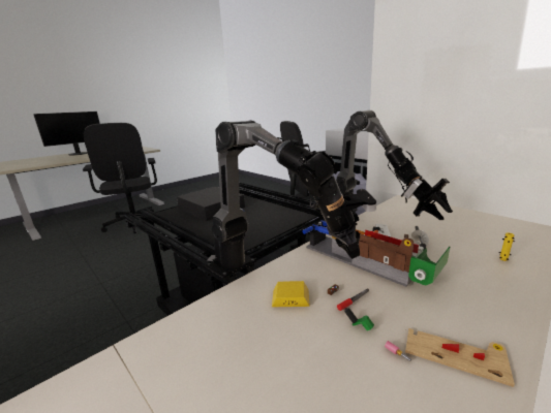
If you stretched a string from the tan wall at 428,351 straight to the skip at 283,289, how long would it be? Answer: ~36.0 cm
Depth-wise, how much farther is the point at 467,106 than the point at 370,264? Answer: By about 33.5 cm.
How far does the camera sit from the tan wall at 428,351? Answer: 57.5 cm.
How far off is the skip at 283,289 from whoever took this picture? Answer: Close to 76.8 cm.
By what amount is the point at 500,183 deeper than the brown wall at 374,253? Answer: 34.2 cm behind.
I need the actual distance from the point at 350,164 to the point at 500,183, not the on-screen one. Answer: 65.7 cm
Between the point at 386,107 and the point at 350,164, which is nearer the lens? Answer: The point at 350,164 is in front.
